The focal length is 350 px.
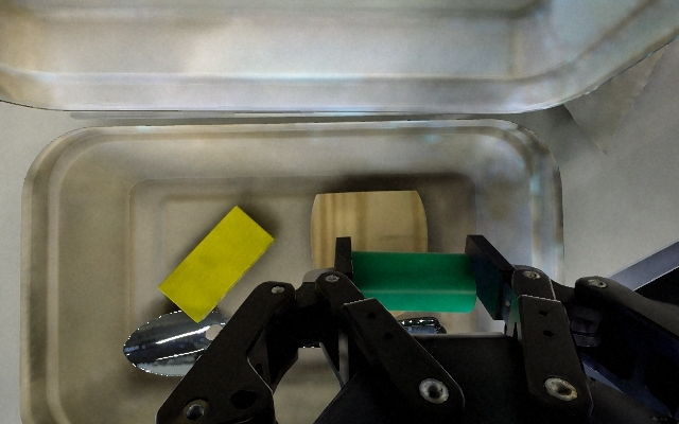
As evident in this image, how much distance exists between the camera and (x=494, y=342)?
0.10m

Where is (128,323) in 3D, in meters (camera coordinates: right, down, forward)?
(-0.119, 0.063, 0.200)

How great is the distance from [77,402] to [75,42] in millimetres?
162

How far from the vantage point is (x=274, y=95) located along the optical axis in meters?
0.15

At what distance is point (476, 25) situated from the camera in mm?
137

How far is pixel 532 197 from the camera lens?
169 mm

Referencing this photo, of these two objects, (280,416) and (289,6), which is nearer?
(289,6)

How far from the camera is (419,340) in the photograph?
9.7 centimetres

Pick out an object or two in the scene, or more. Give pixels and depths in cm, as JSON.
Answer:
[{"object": "yellow block", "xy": [242, 243], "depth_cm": 18.7}]

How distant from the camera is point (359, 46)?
13.8 centimetres

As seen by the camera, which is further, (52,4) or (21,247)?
(21,247)

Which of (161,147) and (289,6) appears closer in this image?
(289,6)

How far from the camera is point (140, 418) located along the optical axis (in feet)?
0.58

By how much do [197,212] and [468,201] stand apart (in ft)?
0.51

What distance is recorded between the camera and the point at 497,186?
0.19 m

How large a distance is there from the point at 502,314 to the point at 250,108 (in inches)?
5.08

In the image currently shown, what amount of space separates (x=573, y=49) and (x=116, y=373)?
0.26m

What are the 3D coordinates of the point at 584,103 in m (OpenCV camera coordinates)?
(0.135, -0.060, 0.195)
